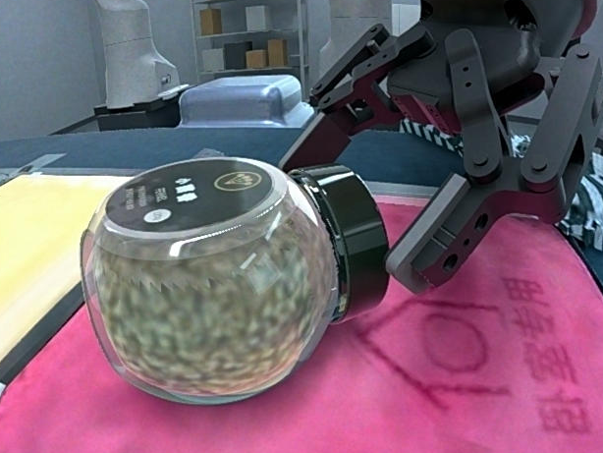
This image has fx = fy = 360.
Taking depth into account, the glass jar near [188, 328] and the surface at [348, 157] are 0.300 m apart.
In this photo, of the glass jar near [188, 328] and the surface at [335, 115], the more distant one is the surface at [335, 115].
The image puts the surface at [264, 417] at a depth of 0.118 m.
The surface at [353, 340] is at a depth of 0.151 m.
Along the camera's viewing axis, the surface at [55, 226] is 0.243 m out.
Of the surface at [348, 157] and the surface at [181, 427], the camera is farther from the surface at [348, 157].
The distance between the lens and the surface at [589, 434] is 0.090 m.
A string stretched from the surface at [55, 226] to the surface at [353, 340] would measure 0.242 m.
